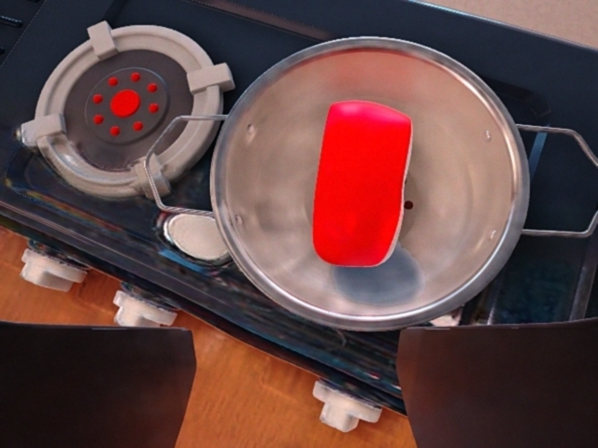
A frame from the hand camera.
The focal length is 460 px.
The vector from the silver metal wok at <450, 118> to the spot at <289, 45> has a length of 8.2 cm.
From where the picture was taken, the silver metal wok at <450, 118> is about 16.5 cm away.
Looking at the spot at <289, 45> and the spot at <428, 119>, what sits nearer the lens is the spot at <428, 119>.
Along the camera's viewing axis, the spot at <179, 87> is 19.8 cm out.
